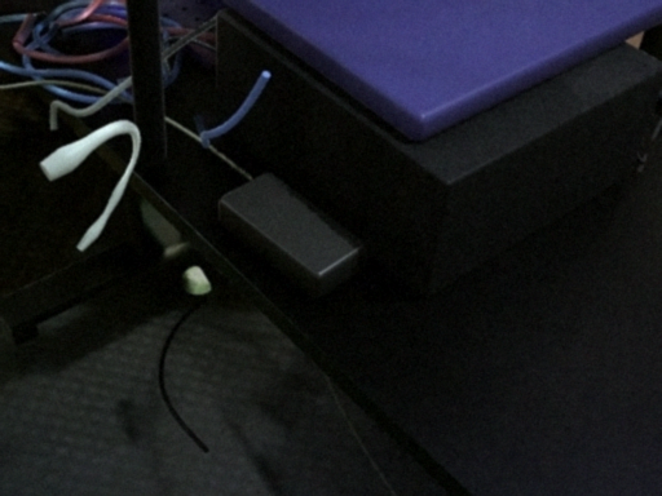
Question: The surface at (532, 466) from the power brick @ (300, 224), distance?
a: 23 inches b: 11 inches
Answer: b

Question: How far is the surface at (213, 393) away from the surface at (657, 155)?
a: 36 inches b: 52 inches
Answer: a

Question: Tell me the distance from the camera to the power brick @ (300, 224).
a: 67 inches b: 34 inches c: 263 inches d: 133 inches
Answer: b

